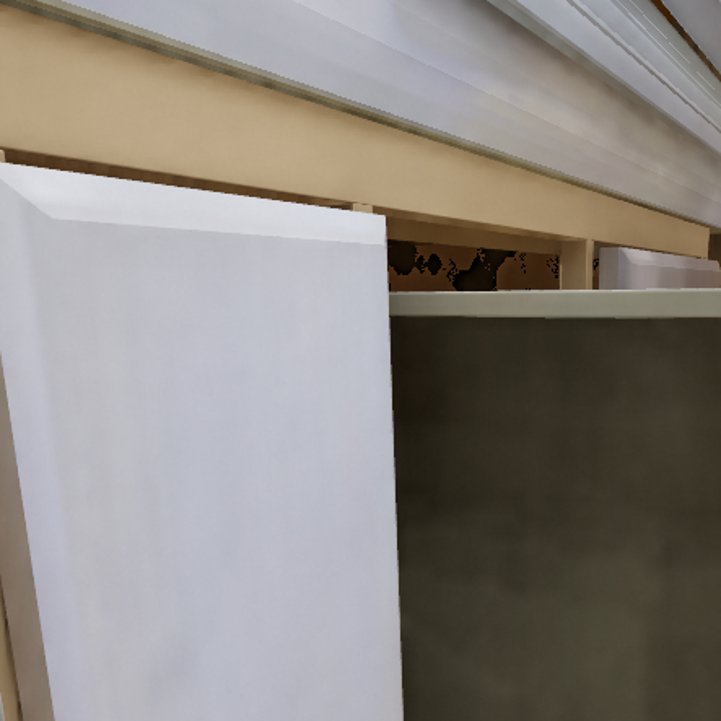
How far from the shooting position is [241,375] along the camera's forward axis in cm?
21.0

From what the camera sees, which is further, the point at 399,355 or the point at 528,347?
the point at 399,355

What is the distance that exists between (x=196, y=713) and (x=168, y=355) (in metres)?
0.09

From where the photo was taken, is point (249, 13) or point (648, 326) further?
point (648, 326)

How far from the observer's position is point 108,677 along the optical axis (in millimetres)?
176

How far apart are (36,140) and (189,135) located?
0.148 feet

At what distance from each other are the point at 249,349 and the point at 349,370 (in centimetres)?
4.4

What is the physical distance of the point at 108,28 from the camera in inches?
8.00

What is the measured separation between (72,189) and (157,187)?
2.4cm

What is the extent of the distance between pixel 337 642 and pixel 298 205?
13.7cm

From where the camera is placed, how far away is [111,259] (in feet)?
0.59

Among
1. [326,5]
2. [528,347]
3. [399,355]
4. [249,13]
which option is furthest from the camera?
[399,355]

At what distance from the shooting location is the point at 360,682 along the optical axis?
254 mm

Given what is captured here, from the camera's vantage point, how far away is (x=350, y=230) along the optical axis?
25.1cm

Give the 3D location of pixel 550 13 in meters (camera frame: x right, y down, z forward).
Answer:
(0.090, -0.159, 0.370)

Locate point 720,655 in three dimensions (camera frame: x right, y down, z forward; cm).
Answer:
(21.6, 17.7, 41.7)

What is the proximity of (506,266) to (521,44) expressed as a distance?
0.55 metres

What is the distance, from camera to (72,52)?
198mm

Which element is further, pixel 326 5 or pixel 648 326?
pixel 648 326

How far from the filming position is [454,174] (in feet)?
1.12

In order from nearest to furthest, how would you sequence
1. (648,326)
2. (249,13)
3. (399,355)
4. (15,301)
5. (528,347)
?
(15,301) < (249,13) < (648,326) < (528,347) < (399,355)

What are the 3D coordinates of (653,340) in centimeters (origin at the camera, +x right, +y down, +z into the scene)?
(17.1, -1.2, 43.1)

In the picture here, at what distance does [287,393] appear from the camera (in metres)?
0.22
